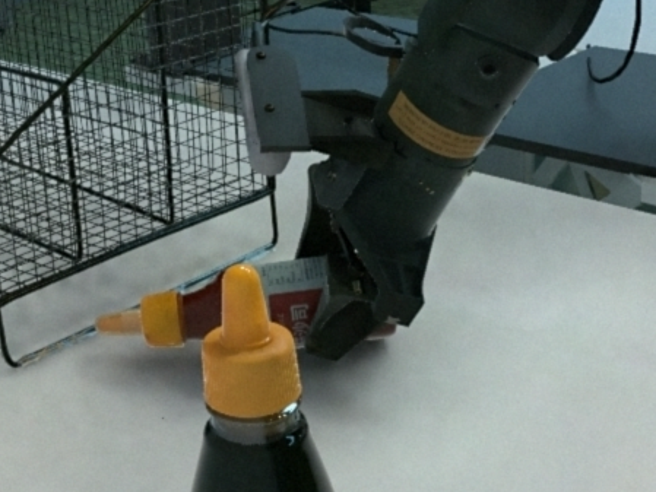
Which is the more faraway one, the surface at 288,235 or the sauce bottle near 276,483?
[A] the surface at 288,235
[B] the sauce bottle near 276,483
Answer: [A] the surface at 288,235
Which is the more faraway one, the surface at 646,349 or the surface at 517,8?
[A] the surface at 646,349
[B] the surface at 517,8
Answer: [A] the surface at 646,349
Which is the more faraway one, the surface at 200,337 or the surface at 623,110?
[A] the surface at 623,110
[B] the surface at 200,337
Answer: [A] the surface at 623,110
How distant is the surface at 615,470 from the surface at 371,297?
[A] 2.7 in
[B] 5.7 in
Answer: [B] 5.7 in
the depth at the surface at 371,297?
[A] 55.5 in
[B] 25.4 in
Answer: [B] 25.4 in
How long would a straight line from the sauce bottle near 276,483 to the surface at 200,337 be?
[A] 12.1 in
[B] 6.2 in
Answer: [A] 12.1 in
